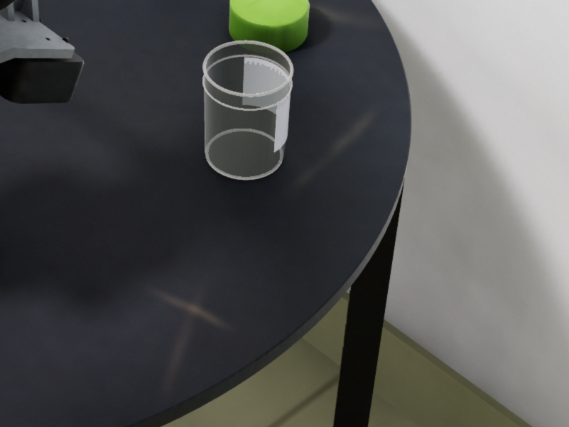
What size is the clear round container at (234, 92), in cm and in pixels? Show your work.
Actual size ≈ 7.8 cm
Opposite edges: (247, 40), (247, 179)
Apparent size = 179 − 40 = 139 px
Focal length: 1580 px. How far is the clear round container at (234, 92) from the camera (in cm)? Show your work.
Distance = focal length × actual size / apparent size = 1580 × 7.8 / 139 = 88.7 cm
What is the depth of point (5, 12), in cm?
77.5
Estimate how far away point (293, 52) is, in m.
0.983
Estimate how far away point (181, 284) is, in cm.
82.8
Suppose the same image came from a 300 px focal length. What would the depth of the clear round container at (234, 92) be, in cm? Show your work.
Distance = focal length × actual size / apparent size = 300 × 7.8 / 139 = 16.8 cm
